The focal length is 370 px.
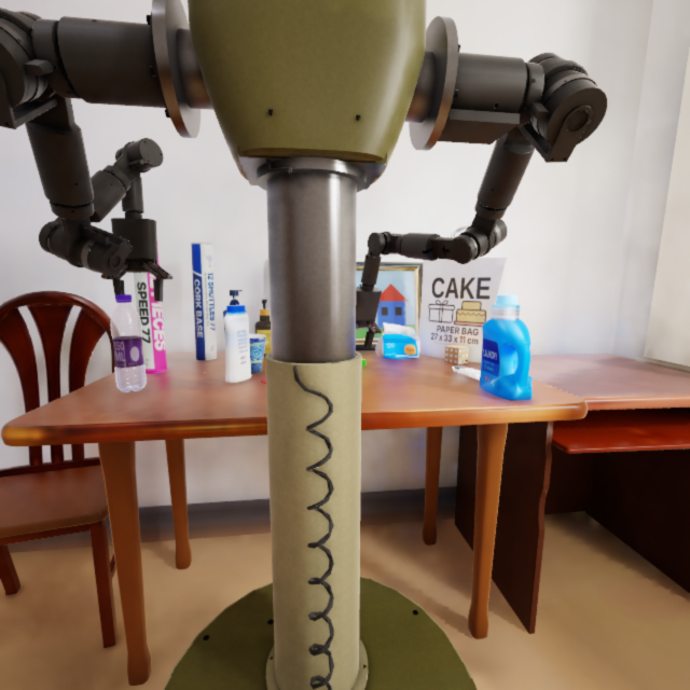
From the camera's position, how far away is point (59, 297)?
125.0cm

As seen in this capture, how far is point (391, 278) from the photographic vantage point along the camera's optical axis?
4.874 ft

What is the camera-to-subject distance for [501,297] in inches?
34.41

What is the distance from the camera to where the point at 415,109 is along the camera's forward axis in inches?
21.60

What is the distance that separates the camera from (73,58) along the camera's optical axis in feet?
1.520

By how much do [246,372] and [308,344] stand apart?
0.530 m

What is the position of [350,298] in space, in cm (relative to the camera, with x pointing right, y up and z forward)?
(0.9, 7.1, 56.0)

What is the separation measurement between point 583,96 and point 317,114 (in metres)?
0.383

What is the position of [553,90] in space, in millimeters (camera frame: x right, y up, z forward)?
(306, 374, 543)

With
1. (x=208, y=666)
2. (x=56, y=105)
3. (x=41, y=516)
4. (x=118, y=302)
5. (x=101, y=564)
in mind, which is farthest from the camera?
(x=101, y=564)

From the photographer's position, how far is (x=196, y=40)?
1.503ft

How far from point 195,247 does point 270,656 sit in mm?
1106

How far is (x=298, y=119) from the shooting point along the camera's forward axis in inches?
18.14

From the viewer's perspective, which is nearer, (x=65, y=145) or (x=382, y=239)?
(x=65, y=145)

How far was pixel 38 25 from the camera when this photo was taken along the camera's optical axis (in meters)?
0.458

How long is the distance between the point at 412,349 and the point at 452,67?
906mm

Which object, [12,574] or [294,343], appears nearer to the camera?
[294,343]
